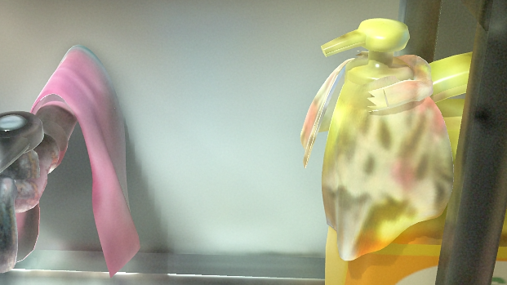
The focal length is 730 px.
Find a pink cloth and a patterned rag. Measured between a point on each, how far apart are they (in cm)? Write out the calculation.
Pink cloth: at (94, 98), depth ~ 58.7 cm
Patterned rag: at (406, 168), depth ~ 44.9 cm
Gap across the image ~ 21.6 cm
Depth gap = 58.7 - 44.9 = 13.8 cm
Straight-line distance = sqrt(gap across the image**2 + depth gap**2) = sqrt(21.6**2 + 13.8**2) = 25.6 cm
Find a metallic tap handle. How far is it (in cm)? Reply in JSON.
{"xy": [22, 130], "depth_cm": 43.8}
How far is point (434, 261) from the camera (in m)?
0.480
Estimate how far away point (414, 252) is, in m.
0.477
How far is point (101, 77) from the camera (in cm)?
61.5
